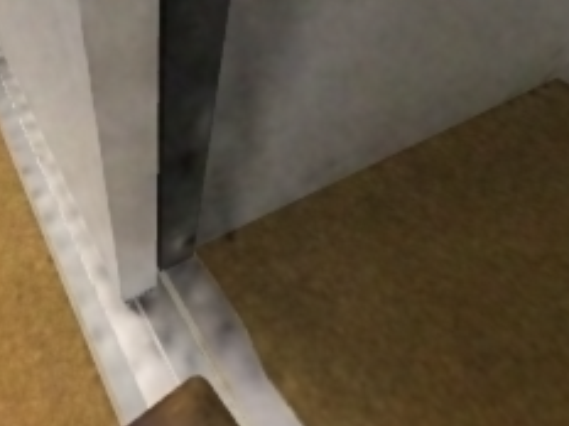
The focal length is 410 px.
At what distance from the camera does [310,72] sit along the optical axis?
13.7 centimetres

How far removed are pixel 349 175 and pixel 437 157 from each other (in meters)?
0.06

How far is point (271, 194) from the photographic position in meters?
0.19

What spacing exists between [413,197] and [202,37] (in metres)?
0.17

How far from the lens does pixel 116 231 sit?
4.68 inches

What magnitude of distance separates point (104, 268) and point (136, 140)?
0.315ft

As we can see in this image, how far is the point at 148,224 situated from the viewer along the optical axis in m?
0.13

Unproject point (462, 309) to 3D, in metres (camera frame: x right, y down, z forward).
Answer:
(0.067, 0.038, 0.204)

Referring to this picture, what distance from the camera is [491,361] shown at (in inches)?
7.63

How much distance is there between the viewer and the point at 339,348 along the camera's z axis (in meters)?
0.18

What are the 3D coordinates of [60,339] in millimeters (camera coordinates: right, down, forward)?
(-217, 120, 357)

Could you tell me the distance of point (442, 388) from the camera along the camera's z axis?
18.1cm

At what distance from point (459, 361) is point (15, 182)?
0.48 meters

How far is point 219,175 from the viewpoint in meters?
0.15

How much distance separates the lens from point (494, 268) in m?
0.22

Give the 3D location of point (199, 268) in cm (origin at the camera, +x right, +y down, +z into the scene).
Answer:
(-4.1, 2.4, 18.2)
